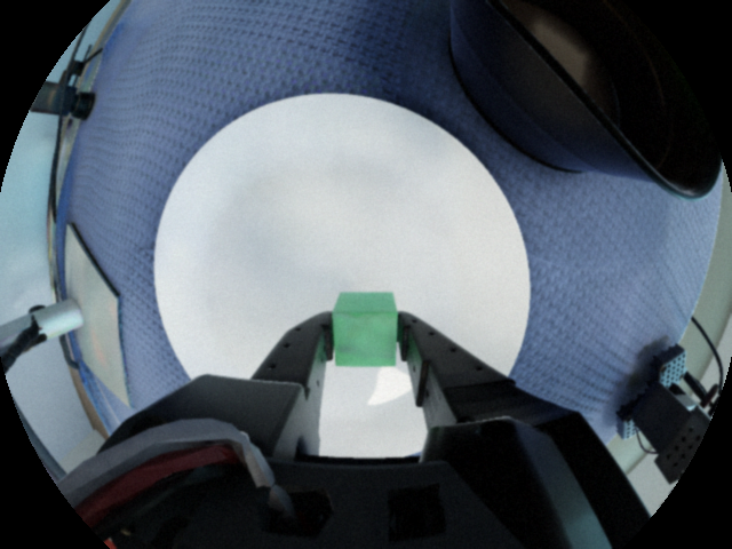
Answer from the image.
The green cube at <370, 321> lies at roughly 0.077m from the camera.
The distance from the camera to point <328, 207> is 0.137m.
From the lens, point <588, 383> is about 0.146m away.
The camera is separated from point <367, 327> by 0.078m.
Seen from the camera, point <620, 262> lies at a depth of 0.122m.
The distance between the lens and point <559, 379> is 0.148m.
